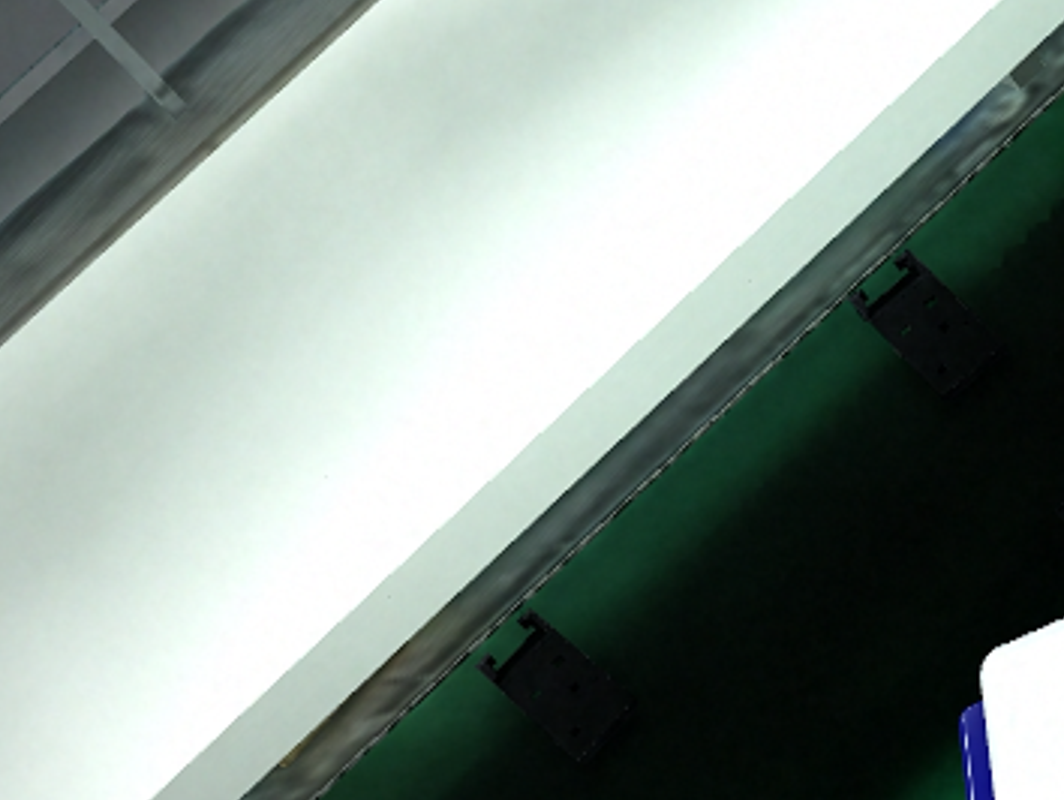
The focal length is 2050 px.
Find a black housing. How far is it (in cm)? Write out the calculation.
Position in the image: (933, 350)
Opposite edges: (898, 354), (955, 297)
Size in pixels = √((955 − 898)² + (354 − 297)²) = 81 px
True size ≈ 7.7 cm
Depth = focal length × true size / size in pixels = 2050 × 7.7 / 81 = 194.9 cm
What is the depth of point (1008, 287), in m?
1.958
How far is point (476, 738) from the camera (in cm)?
197.8
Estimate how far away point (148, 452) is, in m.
1.442
